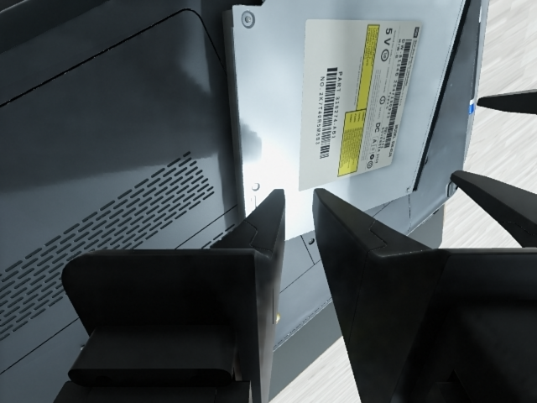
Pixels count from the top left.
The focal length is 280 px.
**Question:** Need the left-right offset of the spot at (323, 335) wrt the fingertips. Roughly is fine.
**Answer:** right: 6 cm

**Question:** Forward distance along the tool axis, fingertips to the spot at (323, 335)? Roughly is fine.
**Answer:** approximately 12 cm

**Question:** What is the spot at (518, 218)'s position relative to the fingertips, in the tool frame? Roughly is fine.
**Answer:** right: 11 cm, down: 2 cm, forward: 2 cm

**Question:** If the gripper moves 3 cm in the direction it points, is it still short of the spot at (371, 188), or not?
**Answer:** yes

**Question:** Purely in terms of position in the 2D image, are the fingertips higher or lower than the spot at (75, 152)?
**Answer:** lower

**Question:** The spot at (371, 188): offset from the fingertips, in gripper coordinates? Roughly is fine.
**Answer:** right: 5 cm, down: 2 cm, forward: 5 cm

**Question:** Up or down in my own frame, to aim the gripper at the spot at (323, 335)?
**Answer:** down

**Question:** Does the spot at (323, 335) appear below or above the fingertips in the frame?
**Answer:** below

